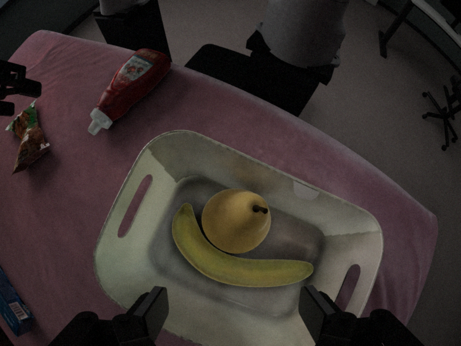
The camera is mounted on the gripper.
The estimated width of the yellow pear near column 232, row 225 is 6.9 centimetres.
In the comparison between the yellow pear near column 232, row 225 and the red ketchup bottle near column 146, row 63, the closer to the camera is the yellow pear.
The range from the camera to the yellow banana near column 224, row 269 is 20.5 centimetres.
